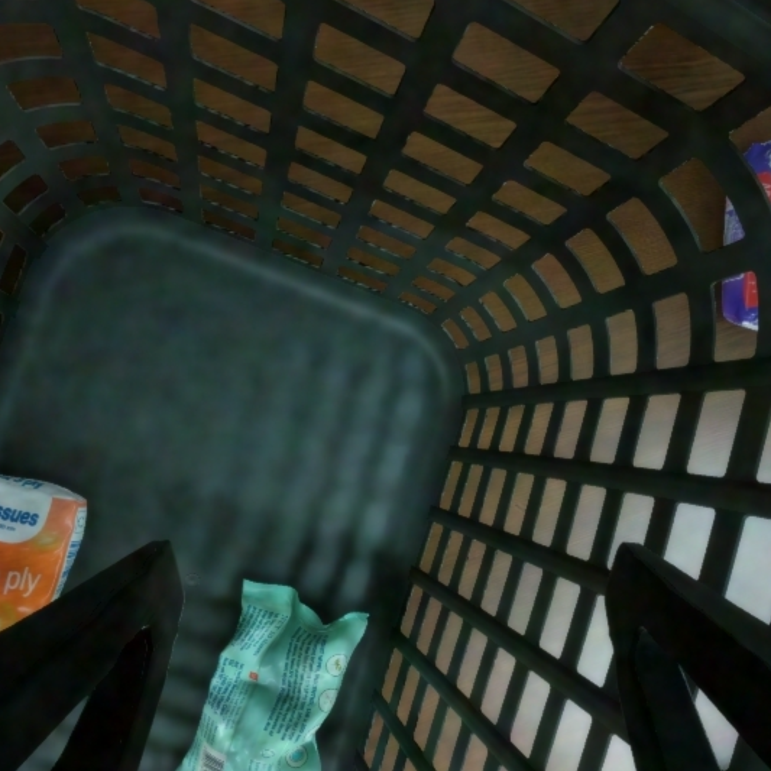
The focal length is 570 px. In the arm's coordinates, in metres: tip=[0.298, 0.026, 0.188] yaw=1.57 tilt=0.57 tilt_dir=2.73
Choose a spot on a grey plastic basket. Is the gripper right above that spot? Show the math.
Grey plastic basket: pixel (178, 381)
Where the gripper would land: (291, 477)
Offset right in the image ≈ -0.060 m
Offset up in the image ≈ 0.051 m
Image right, in the arm's axes = (cos(yaw), sin(yaw)) = (cos(1.57), sin(1.57)) = (0.001, 1.000)
Image up, in the arm's axes = (-sin(yaw), cos(yaw)) = (-1.000, 0.001)
Move = offset right * image right + offset up * image up = -0.060 * (0.001, 1.000) + 0.051 * (-1.000, 0.001) = (-0.051, -0.060) m
Target = tip + move = (0.298, 0.026) + (-0.051, -0.060) = (0.247, -0.034) m
Length of the move = sqrt((-0.051)^2 + (-0.060)^2) = 0.079 m
Lined up (within 0.02 m)? 0.079 >= 0.02, so no
